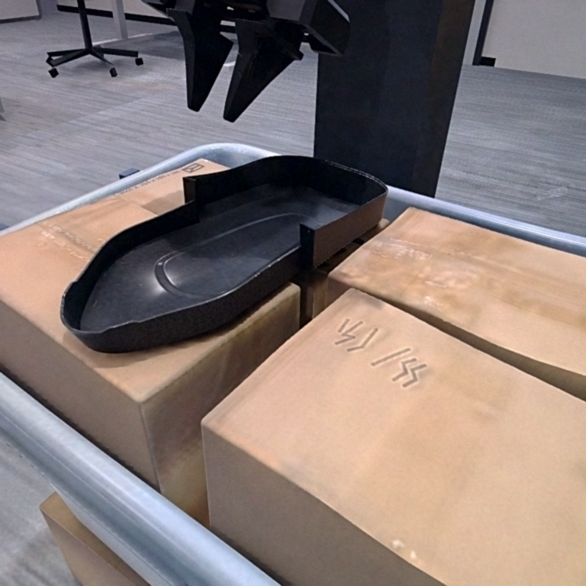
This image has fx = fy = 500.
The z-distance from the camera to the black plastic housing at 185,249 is 42.4 centimeters.
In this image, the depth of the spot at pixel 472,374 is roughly 32.8 centimeters.
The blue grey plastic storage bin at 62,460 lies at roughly 28.7 centimeters from the camera.
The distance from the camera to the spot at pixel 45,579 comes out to 72.0 centimeters.
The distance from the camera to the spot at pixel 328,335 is 34.4 centimeters.
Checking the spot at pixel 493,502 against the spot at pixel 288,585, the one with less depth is the spot at pixel 493,502.
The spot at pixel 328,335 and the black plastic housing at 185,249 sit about 15.6 centimeters from each other.
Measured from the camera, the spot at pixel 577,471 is 27.5 centimeters away.
